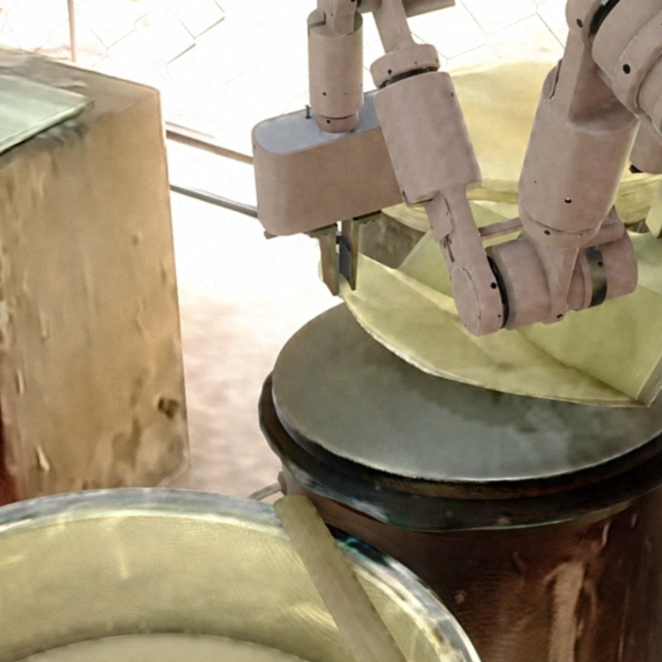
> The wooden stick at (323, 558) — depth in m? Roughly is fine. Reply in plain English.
1.7 meters from the camera.
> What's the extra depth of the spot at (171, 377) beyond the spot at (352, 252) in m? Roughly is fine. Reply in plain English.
Something like 1.3 meters.
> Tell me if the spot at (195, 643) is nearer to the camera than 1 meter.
No.
